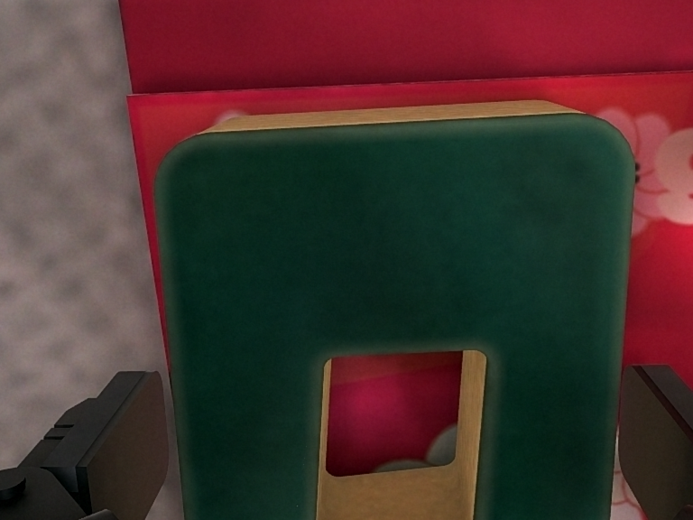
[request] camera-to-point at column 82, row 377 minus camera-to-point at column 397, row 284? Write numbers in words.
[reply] fifty-six millimetres
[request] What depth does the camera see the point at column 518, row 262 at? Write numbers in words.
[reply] one hundred twelve millimetres
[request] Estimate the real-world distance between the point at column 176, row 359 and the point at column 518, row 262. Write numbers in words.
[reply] fifty-three millimetres
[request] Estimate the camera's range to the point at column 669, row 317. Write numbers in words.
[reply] one hundred forty-seven millimetres
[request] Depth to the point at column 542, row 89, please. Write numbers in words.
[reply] one hundred thirty-seven millimetres
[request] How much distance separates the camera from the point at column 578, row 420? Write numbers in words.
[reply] one hundred eighteen millimetres
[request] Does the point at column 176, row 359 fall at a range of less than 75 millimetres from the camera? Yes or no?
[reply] no
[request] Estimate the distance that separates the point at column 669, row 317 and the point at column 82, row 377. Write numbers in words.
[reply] one hundred twenty-two millimetres
